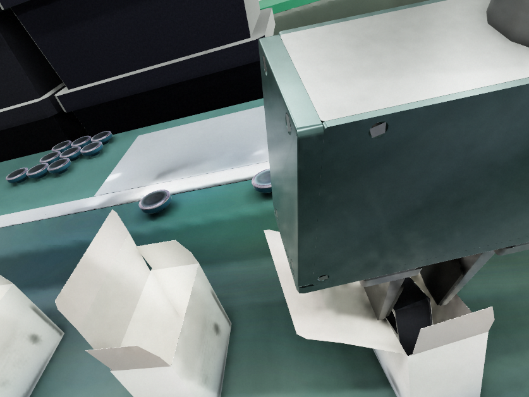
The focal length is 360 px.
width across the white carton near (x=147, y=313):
4.3 inches
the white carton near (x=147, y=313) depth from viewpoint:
12.6 inches
